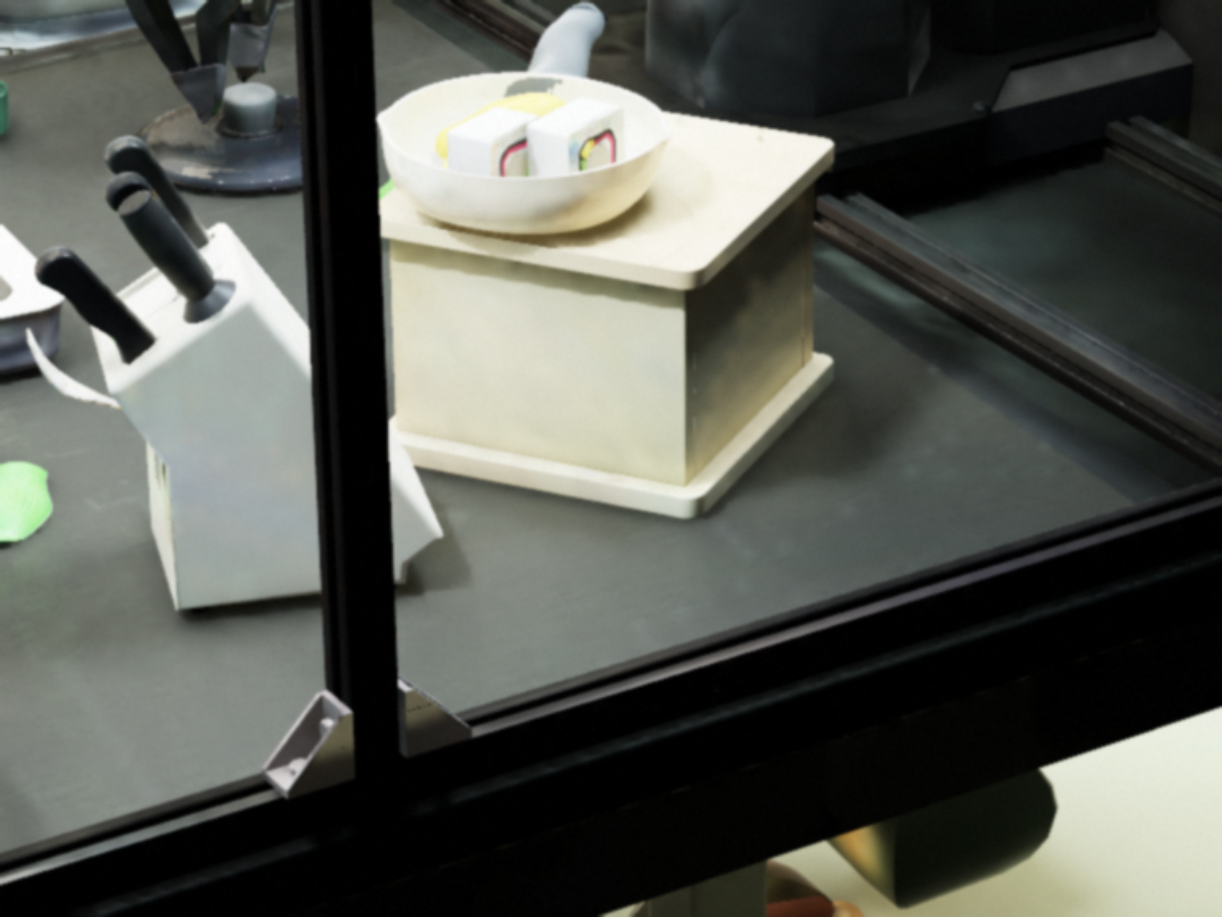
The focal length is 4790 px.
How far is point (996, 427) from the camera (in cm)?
200.5
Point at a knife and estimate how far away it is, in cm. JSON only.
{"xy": [80, 292], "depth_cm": 179.7}
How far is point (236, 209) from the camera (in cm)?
222.1
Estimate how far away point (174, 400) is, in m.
1.82
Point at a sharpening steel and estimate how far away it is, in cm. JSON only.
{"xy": [201, 301], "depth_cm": 180.9}
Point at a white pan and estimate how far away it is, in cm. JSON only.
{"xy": [575, 35], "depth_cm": 202.1}
